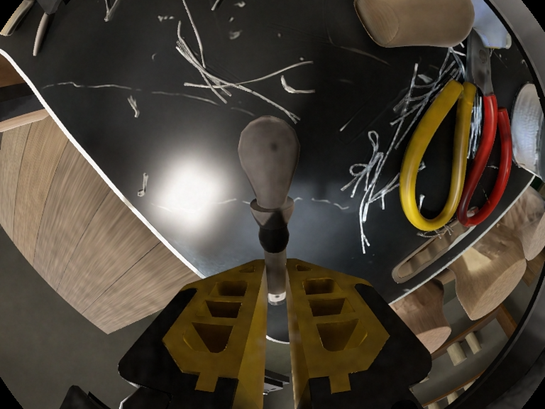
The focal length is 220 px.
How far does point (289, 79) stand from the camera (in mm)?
105

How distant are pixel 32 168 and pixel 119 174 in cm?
83.2

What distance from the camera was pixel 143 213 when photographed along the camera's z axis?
142 millimetres

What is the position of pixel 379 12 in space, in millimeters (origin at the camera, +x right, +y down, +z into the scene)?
(49, -88, 67)

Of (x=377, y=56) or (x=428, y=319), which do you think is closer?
(x=377, y=56)

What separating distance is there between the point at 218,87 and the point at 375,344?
0.409 ft

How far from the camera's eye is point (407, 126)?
114 mm

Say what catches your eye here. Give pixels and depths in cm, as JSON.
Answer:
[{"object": "white string", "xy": [372, 191], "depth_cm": 13.2}]

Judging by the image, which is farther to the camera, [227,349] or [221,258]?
[221,258]

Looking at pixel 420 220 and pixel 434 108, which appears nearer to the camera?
pixel 434 108

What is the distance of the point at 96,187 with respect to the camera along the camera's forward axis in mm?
498

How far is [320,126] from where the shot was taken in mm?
117

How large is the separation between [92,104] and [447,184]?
0.260 meters

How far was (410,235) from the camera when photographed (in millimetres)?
152

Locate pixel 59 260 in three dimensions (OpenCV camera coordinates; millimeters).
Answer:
(-973, 254, 657)

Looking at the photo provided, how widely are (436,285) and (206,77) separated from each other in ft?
2.380

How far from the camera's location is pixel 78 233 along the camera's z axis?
0.578 metres

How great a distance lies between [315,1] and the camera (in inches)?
3.23
